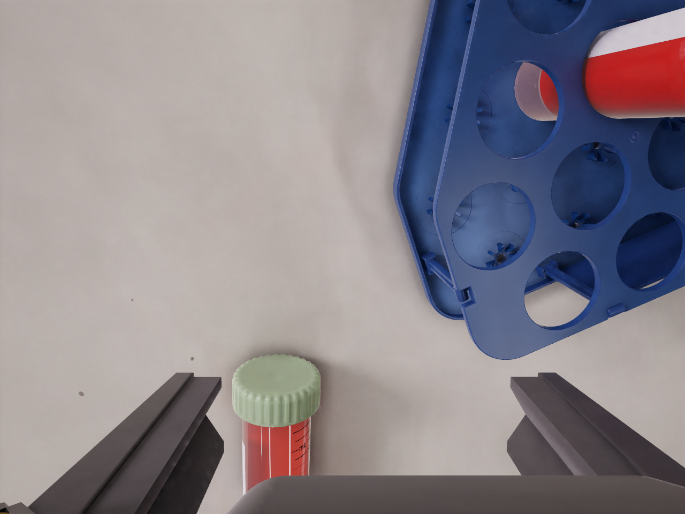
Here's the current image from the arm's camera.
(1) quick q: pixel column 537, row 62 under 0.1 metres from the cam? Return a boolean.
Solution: False
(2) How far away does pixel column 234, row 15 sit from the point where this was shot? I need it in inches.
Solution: Roughly 6.5 inches from the viewpoint.
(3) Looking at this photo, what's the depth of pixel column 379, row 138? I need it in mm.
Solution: 185 millimetres from the camera.
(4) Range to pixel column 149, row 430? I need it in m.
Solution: Looks like 0.096 metres.
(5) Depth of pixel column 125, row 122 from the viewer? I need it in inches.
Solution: Roughly 6.6 inches from the viewpoint.
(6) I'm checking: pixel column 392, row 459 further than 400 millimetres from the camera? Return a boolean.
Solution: False
